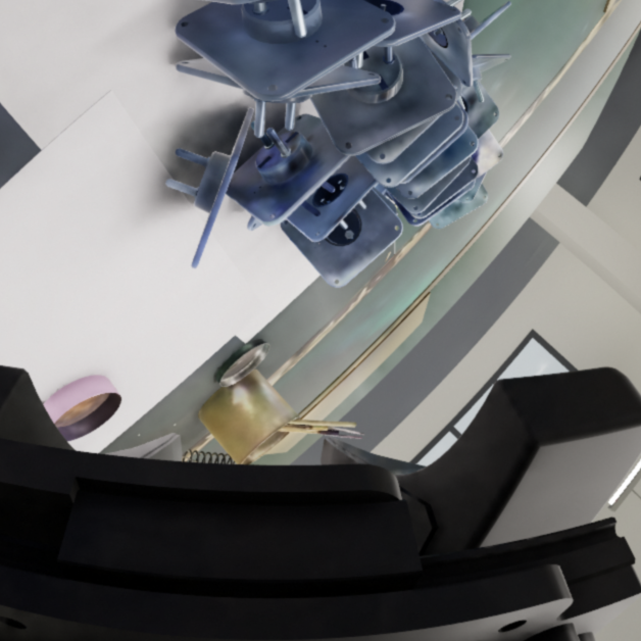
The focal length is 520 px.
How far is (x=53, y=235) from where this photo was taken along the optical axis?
21.0 cm

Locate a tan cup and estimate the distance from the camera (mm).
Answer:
(244, 414), 548 mm

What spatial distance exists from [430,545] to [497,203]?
3.632ft

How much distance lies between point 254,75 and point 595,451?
148 millimetres

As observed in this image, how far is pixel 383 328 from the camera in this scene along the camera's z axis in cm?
107.0

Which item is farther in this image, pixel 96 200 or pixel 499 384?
pixel 96 200

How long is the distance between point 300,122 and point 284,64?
11.7cm

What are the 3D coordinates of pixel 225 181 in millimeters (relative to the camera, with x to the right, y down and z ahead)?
(-38, -56, 201)

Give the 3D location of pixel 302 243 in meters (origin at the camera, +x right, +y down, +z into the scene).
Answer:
(-0.012, -0.053, 0.353)

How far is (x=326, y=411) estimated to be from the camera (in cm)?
136.0

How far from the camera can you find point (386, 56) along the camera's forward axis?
0.215 meters

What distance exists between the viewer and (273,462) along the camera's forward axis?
1.462 m

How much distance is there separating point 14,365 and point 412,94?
25.9 cm

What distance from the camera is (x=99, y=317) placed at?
11.34 inches

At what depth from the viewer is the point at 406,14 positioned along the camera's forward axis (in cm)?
19.6

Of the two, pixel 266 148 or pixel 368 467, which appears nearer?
pixel 368 467

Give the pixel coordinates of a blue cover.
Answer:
[215, 184]

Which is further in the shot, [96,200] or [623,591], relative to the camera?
[96,200]

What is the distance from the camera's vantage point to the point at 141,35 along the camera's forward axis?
163 mm
